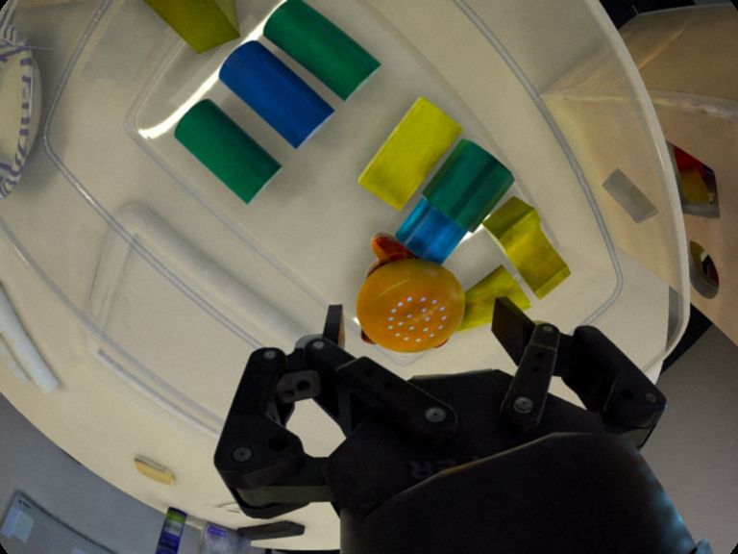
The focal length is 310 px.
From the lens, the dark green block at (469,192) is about 5.9 inches away.
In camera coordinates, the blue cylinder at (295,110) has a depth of 5.2 inches.
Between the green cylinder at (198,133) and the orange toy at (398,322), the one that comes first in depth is the green cylinder.
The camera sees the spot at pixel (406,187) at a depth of 6.5 inches.
